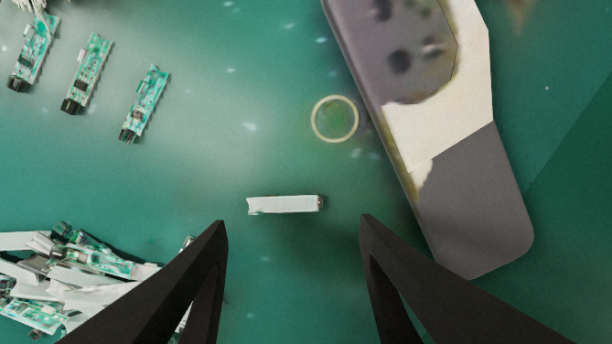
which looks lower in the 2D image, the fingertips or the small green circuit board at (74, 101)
The fingertips are lower in the 2D image.

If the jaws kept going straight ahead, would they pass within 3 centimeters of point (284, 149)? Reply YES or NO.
YES

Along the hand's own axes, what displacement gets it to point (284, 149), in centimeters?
It's 0.3 centimeters left, 1.4 centimeters up and 3.9 centimeters forward in the gripper's frame.

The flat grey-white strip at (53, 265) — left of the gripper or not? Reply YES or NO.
YES

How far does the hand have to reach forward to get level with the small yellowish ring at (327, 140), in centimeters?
Roughly 3.8 centimeters.

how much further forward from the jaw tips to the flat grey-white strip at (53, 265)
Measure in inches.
0.3 inches more.

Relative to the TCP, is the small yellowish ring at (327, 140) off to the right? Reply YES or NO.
YES

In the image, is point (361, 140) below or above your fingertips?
In the image, point (361, 140) is above the fingertips.

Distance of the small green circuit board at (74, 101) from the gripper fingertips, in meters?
Around 0.111 meters, I'd say.

